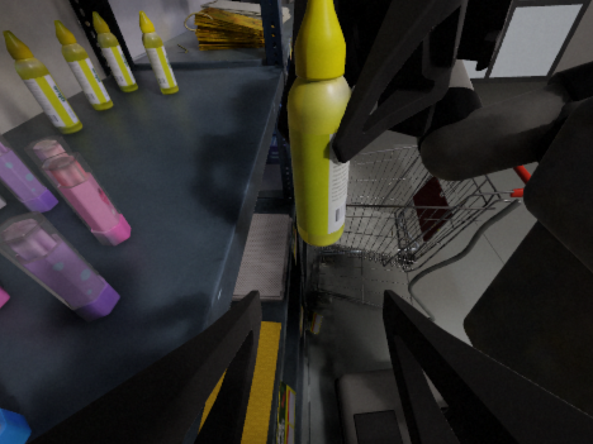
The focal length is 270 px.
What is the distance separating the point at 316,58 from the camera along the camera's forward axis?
90mm

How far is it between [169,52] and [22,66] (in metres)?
0.441

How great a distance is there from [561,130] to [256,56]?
58.5 cm

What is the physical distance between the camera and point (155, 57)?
41.6cm

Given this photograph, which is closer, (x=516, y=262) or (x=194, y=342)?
(x=194, y=342)

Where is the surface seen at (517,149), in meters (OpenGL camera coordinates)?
(0.247, 0.082, -0.281)

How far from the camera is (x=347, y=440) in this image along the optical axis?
3.290 feet

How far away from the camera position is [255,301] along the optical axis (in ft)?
0.349

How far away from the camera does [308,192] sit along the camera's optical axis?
132mm

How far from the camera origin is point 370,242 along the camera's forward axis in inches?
46.55

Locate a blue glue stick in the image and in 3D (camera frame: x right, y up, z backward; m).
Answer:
(9, 442), at (-0.126, -0.096, -0.135)

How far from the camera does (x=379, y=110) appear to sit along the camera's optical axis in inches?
4.84

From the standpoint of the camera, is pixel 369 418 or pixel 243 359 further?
pixel 369 418

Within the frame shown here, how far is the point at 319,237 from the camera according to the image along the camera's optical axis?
154mm

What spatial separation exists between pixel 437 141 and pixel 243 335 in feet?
1.072

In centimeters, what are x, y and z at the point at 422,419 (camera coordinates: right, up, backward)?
(3.7, -5.7, -8.4)

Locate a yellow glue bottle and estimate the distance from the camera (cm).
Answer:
(316, 195), 13.2 cm

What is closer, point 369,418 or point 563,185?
point 563,185

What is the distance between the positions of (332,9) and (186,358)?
0.113m

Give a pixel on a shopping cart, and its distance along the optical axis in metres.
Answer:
(430,200), 1.084 metres
